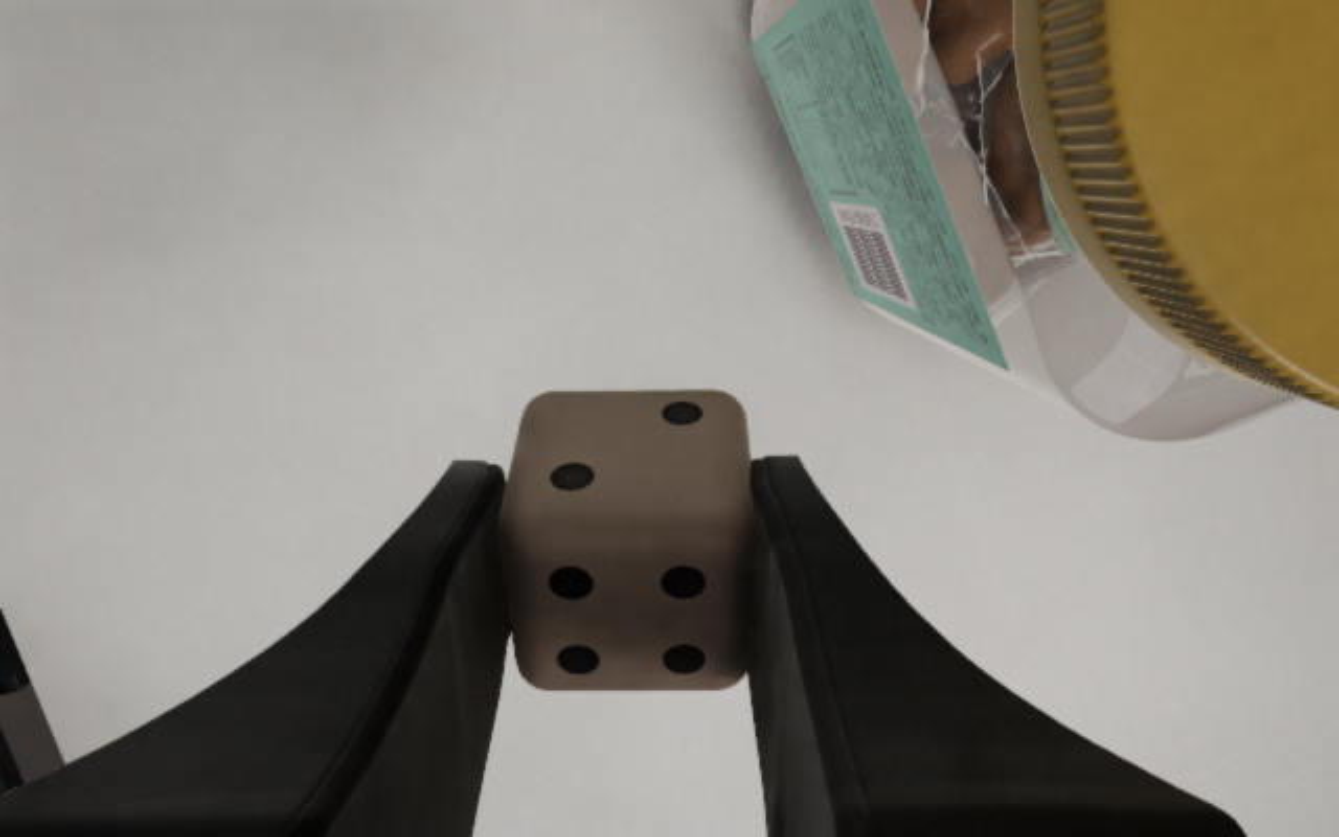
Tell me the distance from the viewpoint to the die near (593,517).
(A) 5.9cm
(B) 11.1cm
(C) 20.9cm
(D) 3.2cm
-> (B)
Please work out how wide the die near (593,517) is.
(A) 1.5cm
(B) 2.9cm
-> (B)
